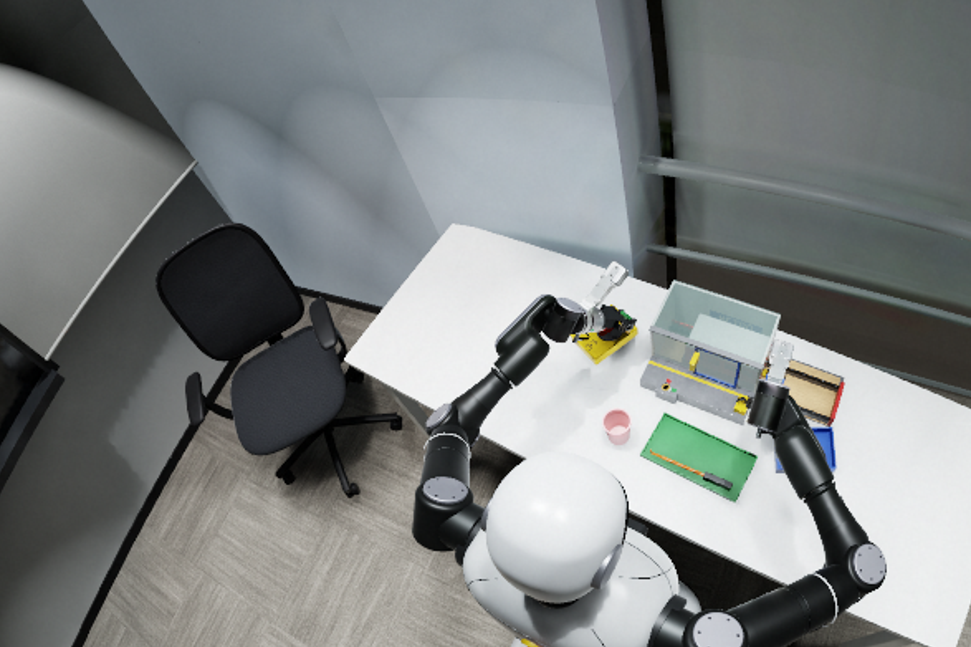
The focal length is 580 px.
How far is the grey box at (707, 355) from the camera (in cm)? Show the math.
True span ≈ 27.5 cm
Opposite edges: (691, 406), (726, 296)
Span in the image = √((726 - 691)² + (406 - 296)²) = 115 px
Depth = focal length · true span / span in the image = 580 · 27.5 / 115 = 138.7 cm
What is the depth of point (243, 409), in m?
2.09
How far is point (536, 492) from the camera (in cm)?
60.1
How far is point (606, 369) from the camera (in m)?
1.48
